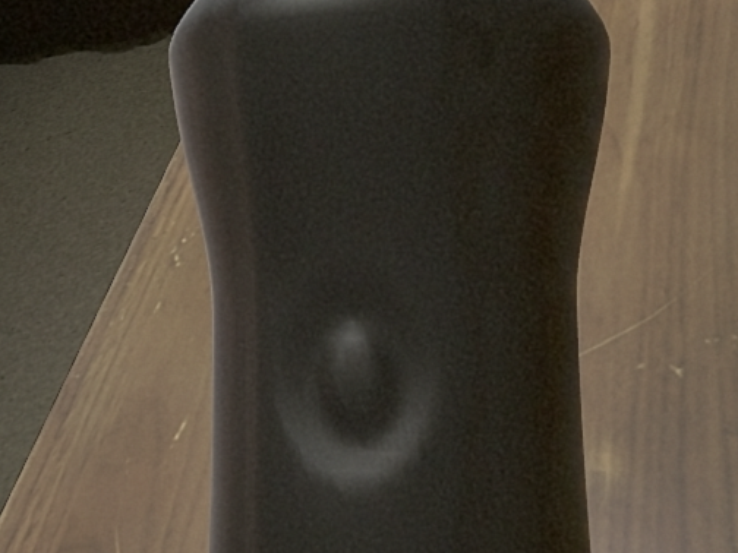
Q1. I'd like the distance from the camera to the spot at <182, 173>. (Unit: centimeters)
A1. 55.0 centimeters

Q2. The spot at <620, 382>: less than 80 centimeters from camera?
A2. yes

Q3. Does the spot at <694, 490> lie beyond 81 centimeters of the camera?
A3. no

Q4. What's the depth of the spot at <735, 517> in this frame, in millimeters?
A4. 344 millimeters

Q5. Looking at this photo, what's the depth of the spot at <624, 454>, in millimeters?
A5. 371 millimeters

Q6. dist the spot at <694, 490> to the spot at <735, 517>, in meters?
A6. 0.015 meters

